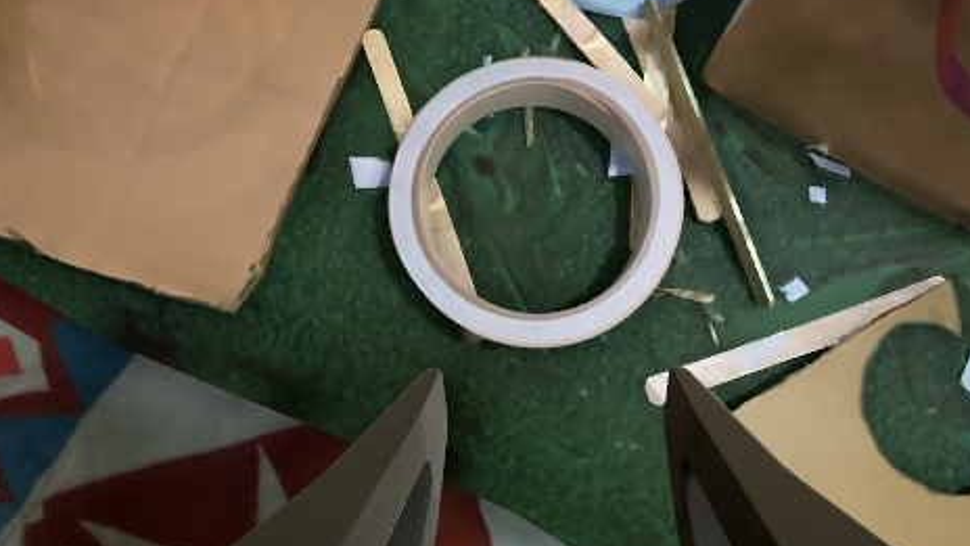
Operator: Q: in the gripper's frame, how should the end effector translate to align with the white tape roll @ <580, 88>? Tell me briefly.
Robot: 0.9 cm to the right and 1.9 cm up.
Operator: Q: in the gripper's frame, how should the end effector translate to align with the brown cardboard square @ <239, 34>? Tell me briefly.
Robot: 11.3 cm to the left and 3.3 cm up.
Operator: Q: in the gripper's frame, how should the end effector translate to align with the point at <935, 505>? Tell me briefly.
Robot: 12.6 cm to the right and 10.0 cm down.
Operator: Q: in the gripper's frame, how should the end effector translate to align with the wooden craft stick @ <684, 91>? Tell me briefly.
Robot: 4.8 cm to the right and 1.4 cm up.
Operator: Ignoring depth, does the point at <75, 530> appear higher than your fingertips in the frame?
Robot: No.
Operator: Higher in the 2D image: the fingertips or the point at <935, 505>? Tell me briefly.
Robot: The fingertips are higher in the 2D image.
